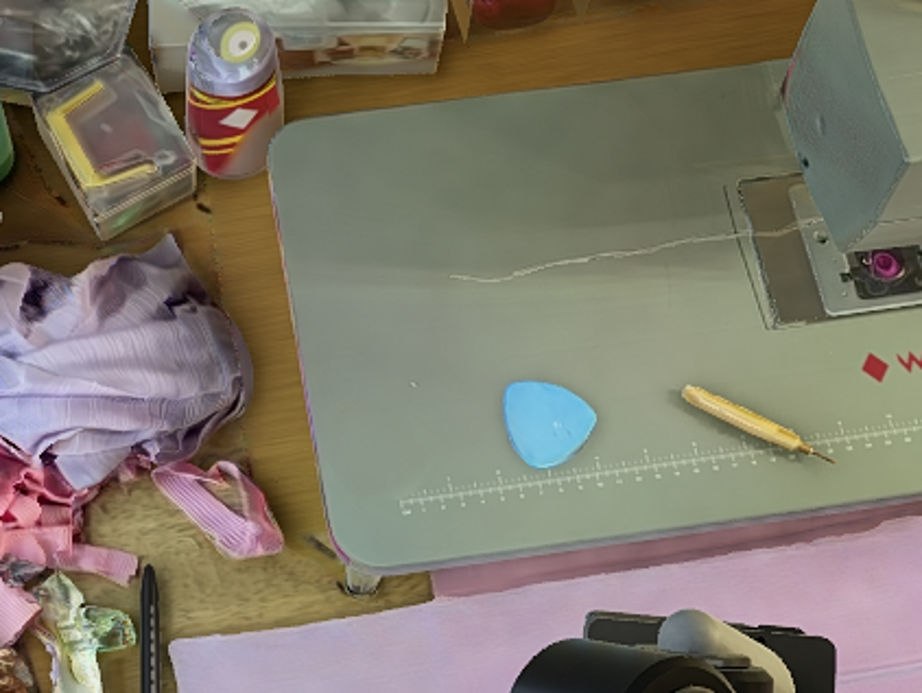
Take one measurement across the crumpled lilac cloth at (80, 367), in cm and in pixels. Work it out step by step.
Actual size ≈ 11.4 cm
Edge pixels: (54, 273), (109, 472)
Size in the image = √((109 - 54)² + (472 - 273)²) = 206 px
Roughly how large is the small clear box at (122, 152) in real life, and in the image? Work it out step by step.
Actual size ≈ 9.0 cm
Edge pixels: (80, 78), (155, 211)
Size in the image = √((155 - 80)² + (211 - 78)²) = 153 px
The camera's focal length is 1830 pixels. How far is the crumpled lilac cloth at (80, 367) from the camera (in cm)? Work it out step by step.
Distance from the camera = focal length · actual size / size in the image = 1830 · 11.4 / 206 = 101.3 cm
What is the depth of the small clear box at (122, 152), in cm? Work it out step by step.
Distance from the camera = focal length · actual size / size in the image = 1830 · 9.0 / 153 = 107.6 cm
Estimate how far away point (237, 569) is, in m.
0.990
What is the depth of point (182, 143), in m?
1.057
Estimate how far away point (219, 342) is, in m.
1.030
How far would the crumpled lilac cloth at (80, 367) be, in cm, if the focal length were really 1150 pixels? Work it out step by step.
Distance from the camera = focal length · actual size / size in the image = 1150 · 11.4 / 206 = 63.6 cm
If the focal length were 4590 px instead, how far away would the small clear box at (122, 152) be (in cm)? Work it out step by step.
Distance from the camera = focal length · actual size / size in the image = 4590 · 9.0 / 153 = 270.0 cm
